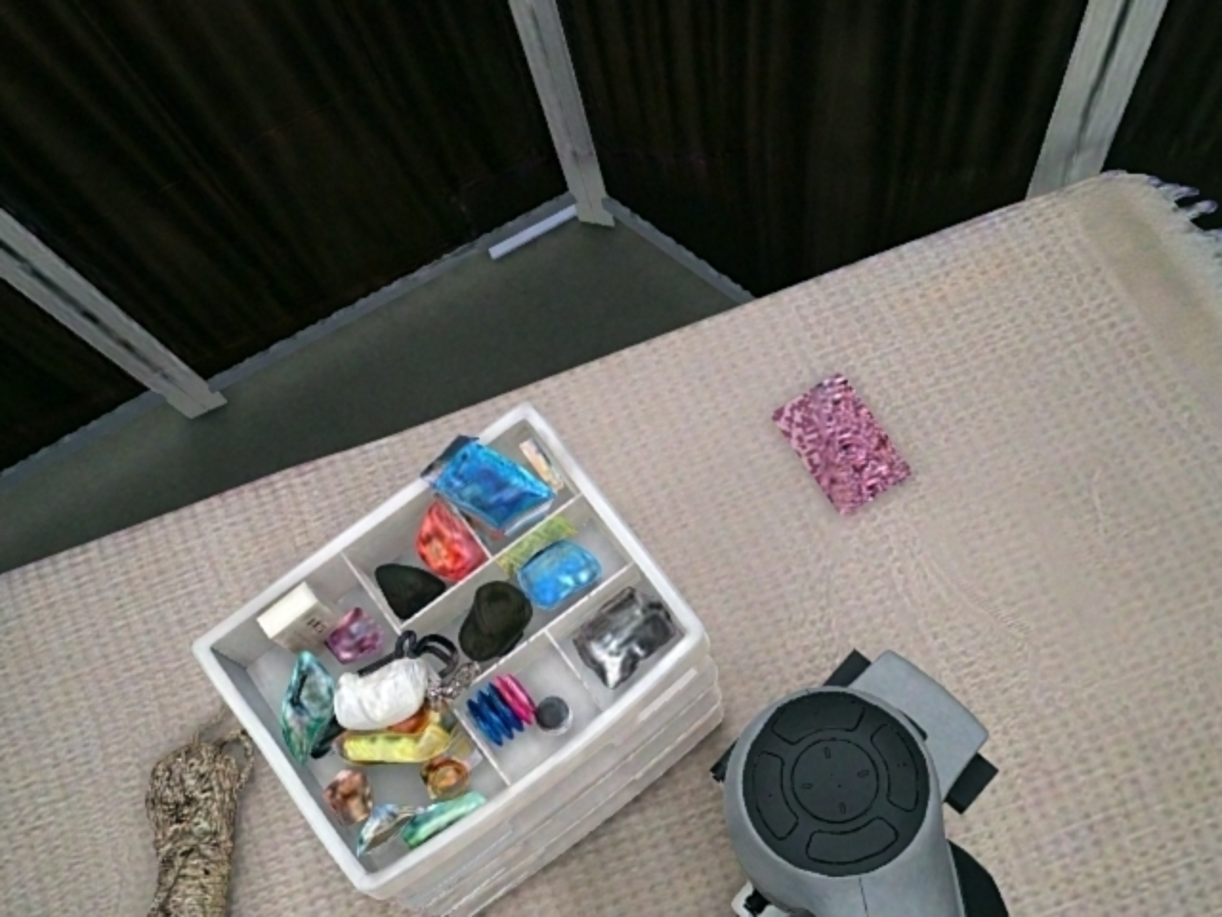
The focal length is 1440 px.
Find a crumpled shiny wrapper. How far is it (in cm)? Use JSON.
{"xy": [375, 830], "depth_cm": 69.9}
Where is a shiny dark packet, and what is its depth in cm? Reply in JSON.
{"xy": [632, 619], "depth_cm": 74.2}
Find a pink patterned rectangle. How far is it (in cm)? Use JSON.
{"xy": [816, 430], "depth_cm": 97.6}
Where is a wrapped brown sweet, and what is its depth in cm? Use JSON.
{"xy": [356, 795], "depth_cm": 71.0}
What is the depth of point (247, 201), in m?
1.422
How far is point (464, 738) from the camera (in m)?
0.726
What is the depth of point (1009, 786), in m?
0.890
